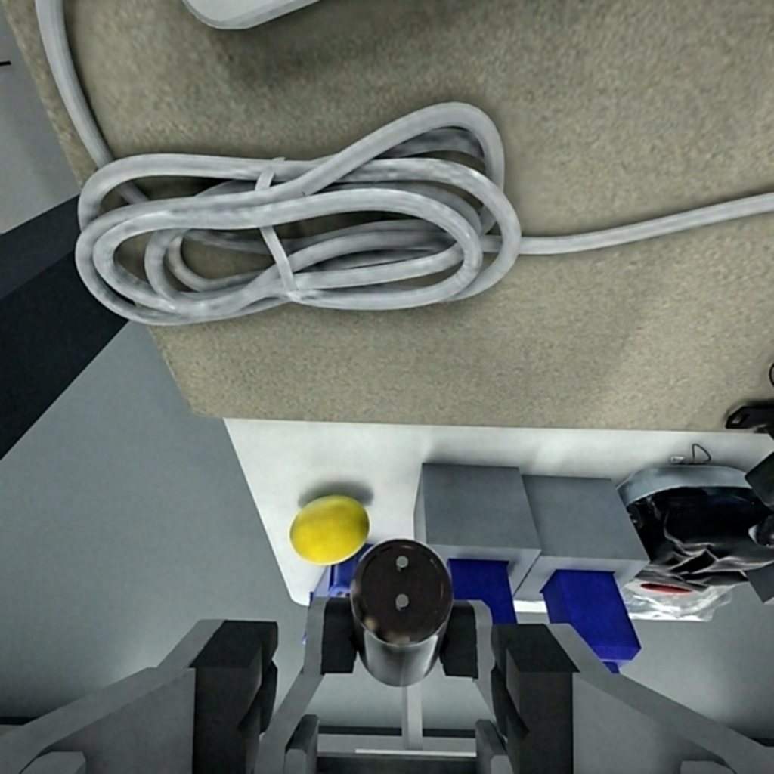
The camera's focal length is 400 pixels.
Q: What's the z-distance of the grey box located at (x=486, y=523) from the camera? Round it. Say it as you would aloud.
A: Thirty-three centimetres.
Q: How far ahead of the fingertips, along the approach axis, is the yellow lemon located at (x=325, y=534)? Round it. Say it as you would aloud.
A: Twenty-eight centimetres.
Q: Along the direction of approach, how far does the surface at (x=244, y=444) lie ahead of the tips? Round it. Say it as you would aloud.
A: Twenty-eight centimetres.
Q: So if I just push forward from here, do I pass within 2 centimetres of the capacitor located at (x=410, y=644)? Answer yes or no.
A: Yes.
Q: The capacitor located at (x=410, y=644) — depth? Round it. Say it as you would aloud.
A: Ten centimetres.
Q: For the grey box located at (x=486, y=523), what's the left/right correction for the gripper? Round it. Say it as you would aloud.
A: Right eight centimetres.
